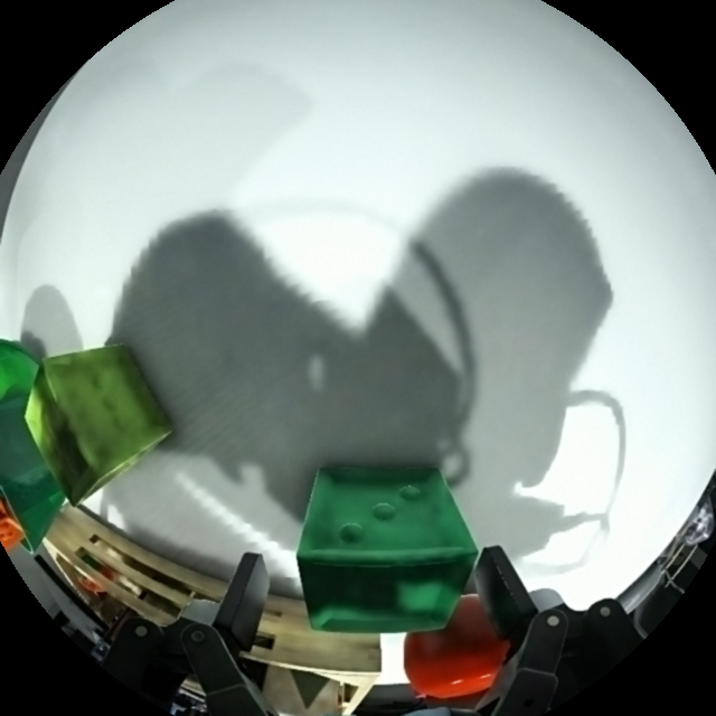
Input: The surface at (253, 262) is the target. How far do I shift sideways and vertically to align (cm)?
Output: Just 4.9 cm left and 11.9 cm up.
Input: Which way is the surface at (307, 142) from the gripper, left or right?
Output: That's left.
Input: What is the remaining forward travel for the fingers to reach the surface at (404, 62) (cm)?
Output: Around 1.8 cm to go.
Input: You're looking through the wrist camera. How would you move to aim straight at the surface at (404, 62) (cm)?
Output: Adjust 1.8 cm right and 23.6 cm up.
Input: Robot self-check: advance 5 cm in gripper direction; still short of the surface at (253, 262)? Answer yes or no.
Output: No
